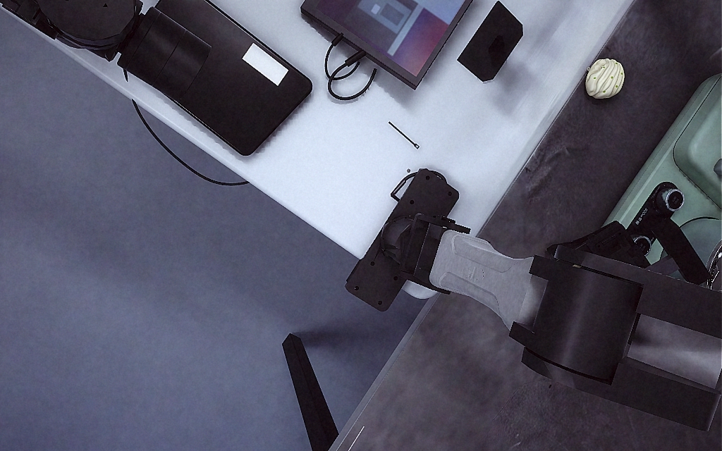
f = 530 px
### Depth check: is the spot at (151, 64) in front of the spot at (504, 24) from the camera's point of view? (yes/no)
Yes

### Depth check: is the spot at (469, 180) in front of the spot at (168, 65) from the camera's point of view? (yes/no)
No

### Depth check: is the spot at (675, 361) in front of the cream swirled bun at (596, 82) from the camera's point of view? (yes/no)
Yes

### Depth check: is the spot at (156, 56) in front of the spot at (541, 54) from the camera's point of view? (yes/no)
Yes

